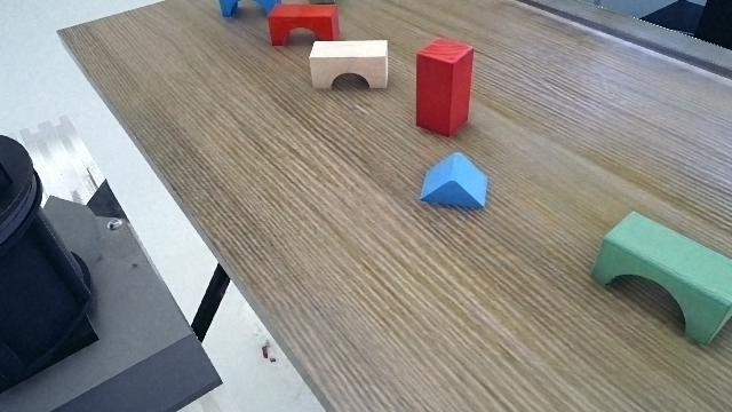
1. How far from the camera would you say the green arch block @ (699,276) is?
246 mm
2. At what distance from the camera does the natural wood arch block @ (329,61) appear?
435 mm
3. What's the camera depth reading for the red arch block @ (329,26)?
498 mm
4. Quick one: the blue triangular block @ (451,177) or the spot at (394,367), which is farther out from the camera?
the blue triangular block @ (451,177)
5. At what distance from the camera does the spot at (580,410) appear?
234 mm
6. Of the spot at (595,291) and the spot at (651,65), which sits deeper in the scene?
the spot at (651,65)
